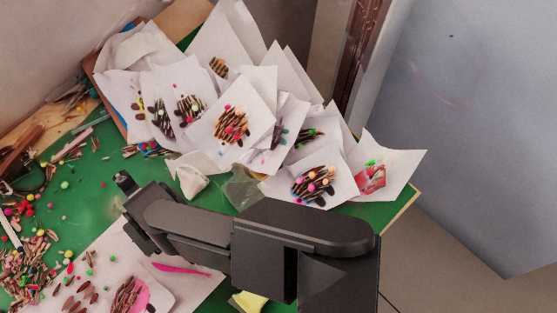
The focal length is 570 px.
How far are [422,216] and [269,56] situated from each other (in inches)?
36.94

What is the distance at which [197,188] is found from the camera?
1.025 meters

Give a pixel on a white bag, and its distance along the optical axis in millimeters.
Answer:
(190, 181), 1021 millimeters

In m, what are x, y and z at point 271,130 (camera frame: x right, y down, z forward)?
(-0.011, -0.044, 0.993)

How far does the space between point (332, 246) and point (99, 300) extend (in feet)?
1.726

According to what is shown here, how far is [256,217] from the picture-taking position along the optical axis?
0.688 m

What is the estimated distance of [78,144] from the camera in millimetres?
1073

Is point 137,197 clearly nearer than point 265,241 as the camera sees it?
No

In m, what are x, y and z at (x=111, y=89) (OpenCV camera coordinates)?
(-0.309, -0.125, 1.067)

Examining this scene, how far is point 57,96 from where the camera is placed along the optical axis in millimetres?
1101

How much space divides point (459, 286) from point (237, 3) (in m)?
1.111

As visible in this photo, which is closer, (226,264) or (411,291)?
(226,264)

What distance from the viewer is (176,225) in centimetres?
75.1

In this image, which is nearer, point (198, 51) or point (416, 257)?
point (198, 51)

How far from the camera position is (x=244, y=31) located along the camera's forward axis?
115.4 cm

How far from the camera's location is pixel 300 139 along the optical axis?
1.042 metres

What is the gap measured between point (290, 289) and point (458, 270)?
1.219m

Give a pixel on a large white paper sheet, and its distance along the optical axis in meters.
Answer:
[191,291], 0.987 meters

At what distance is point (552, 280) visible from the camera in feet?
5.784
